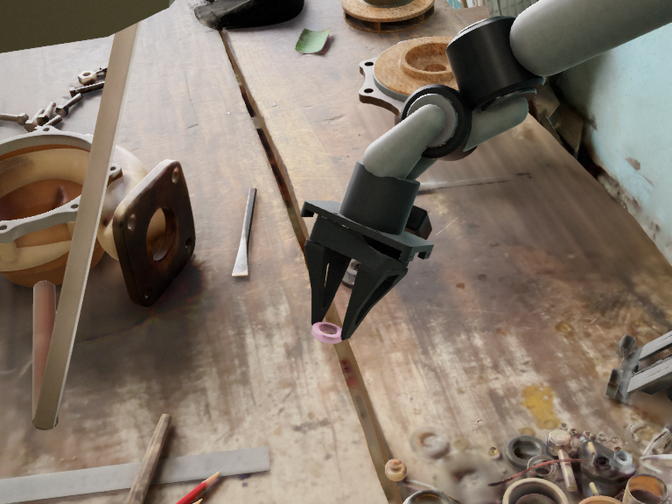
* **extra camera distance the curled green scrap at (313,39) compared to point (563,450):** 61.0 centimeters
* **extra camera distance point (115,201) compared to the pink ring at (324,337):** 11.7 centimeters
* **extra camera distance the grey bracket at (634,382) compared to point (575,47):** 12.0 centimeters
* **extra camera distance point (132,484) compared to point (573,15):** 9.7 centimeters
* **nearer the camera, the steel ruler at (95,484) or point (360,14):** the steel ruler at (95,484)
* **the dark grey ring seal at (542,448) distance from viewpoint:** 71.4 centimeters
* **point (401,17) distance to camera:** 129.2 centimeters
